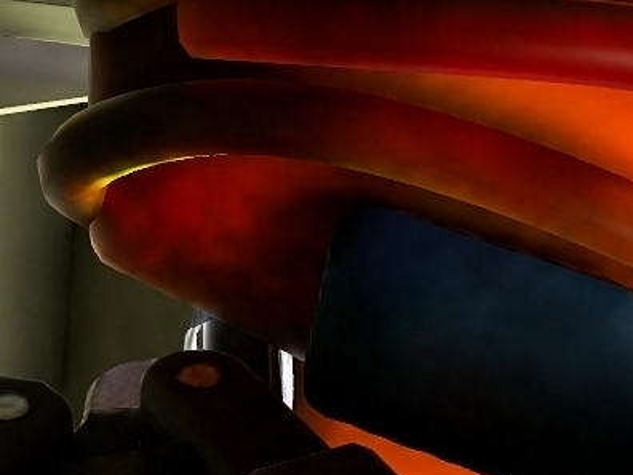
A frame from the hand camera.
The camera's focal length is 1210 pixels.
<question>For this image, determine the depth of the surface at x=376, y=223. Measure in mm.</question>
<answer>102</answer>
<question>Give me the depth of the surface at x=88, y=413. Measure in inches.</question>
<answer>4.8</answer>
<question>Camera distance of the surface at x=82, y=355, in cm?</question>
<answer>83.1</answer>
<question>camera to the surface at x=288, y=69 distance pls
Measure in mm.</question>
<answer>100</answer>
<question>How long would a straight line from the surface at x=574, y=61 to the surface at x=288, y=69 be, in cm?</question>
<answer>2.4</answer>
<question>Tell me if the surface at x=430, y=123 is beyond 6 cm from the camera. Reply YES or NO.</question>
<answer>YES</answer>
